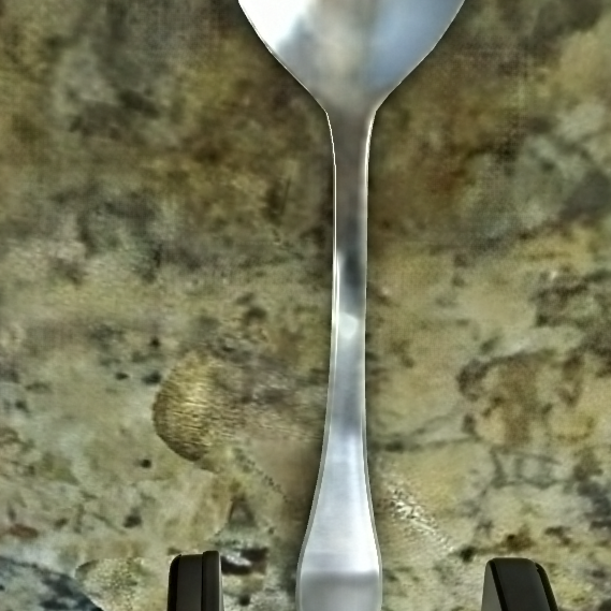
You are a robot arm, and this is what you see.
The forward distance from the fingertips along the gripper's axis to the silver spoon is 65 mm.
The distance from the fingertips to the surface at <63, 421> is 94 mm.
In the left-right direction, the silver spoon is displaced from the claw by 3 mm to the right.
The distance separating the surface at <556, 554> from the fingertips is 106 mm.
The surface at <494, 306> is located 80 mm from the end effector's fingertips.
